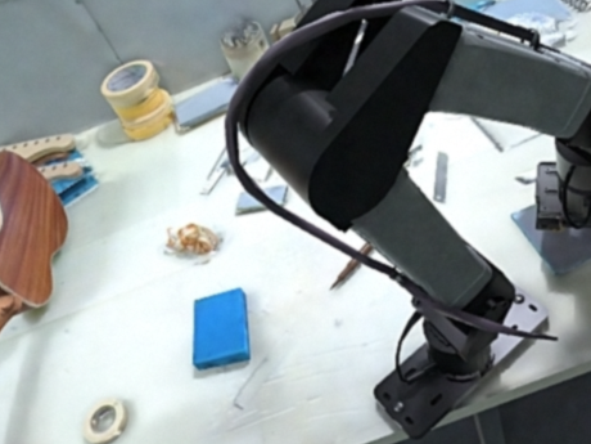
shallower of the spot at (361,202) and the brown ukulele near (7,279): the spot at (361,202)
shallower of the spot at (321,237) and the blue sanding block near (224,324): the spot at (321,237)
shallower of the spot at (405,200) and the spot at (463,36): the spot at (463,36)
shallower of the spot at (405,148) and the spot at (574,212): the spot at (405,148)
